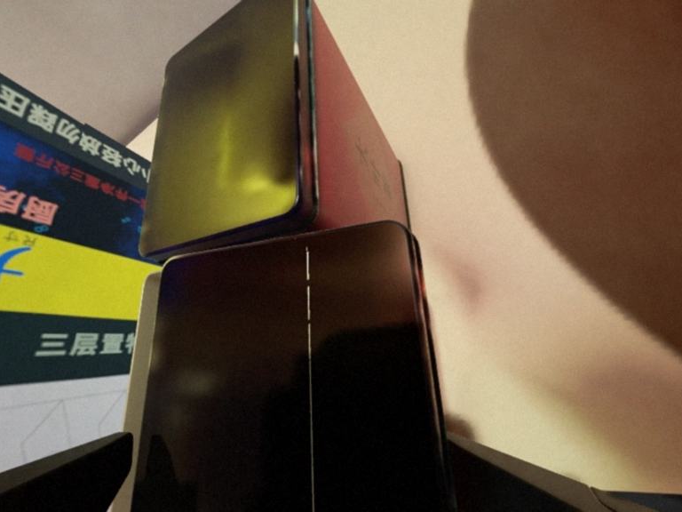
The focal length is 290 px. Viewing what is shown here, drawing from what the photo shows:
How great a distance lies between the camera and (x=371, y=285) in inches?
3.10

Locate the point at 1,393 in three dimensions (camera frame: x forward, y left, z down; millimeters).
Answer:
(148, 210, 85)

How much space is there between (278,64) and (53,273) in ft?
0.721

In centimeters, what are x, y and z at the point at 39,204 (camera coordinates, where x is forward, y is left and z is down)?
(18.2, 22.4, -3.9)

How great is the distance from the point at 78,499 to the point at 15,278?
0.648ft

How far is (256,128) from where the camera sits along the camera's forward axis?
0.109 m

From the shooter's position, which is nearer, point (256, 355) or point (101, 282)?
point (256, 355)

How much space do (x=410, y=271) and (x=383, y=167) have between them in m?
0.148

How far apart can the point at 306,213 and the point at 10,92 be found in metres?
0.264

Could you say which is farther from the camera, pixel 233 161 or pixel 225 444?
pixel 233 161

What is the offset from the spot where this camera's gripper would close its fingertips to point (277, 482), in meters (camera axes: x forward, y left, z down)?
(-0.010, 0.000, 0.001)

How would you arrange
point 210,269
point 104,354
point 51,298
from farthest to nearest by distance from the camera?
point 104,354
point 51,298
point 210,269

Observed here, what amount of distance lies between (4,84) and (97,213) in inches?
4.10

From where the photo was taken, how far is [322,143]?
11.7cm

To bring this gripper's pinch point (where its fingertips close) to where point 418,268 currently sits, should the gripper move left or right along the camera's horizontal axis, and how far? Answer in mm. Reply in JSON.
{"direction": "right", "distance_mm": 38}

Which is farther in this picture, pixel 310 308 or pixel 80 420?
pixel 80 420

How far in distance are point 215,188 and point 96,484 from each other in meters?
0.096

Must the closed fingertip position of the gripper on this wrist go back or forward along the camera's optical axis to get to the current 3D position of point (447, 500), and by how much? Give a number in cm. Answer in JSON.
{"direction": "back", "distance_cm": 1.8}

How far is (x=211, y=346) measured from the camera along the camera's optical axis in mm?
87

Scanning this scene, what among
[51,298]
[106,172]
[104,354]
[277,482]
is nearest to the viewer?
[277,482]

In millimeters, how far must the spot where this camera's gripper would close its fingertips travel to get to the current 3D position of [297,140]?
98

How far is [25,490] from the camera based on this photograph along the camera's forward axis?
0.044 metres

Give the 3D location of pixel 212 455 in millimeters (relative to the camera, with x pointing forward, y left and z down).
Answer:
(78, 37, 57)

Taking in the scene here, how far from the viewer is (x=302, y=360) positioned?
0.078 meters

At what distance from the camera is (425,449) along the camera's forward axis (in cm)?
6.6

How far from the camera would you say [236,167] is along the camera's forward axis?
0.108m

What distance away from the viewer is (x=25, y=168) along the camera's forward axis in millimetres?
177
